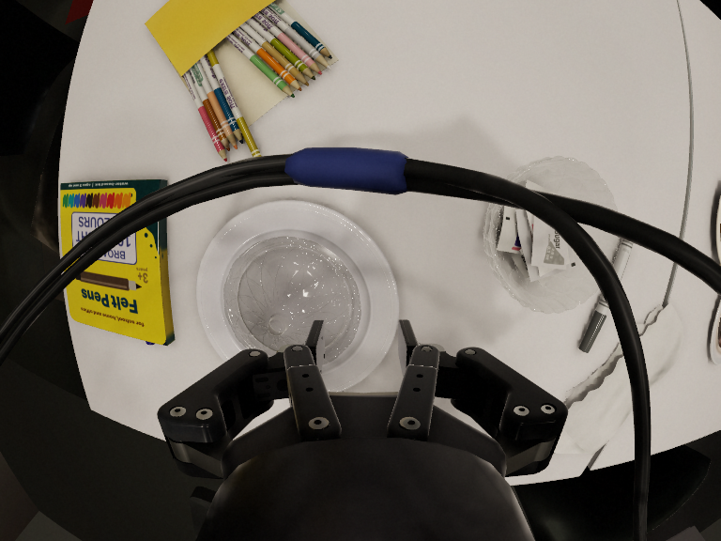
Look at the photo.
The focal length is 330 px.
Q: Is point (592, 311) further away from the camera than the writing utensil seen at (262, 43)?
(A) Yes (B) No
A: (A)
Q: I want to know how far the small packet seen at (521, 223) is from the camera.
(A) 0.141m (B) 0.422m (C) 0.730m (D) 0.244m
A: (D)
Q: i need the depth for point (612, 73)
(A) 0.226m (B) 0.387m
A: (A)
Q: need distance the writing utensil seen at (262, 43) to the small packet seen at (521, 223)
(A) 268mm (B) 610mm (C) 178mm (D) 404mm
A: (A)
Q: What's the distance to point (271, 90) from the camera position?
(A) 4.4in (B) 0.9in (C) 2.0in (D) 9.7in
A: (D)
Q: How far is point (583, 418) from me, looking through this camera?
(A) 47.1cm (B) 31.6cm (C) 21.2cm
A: (B)
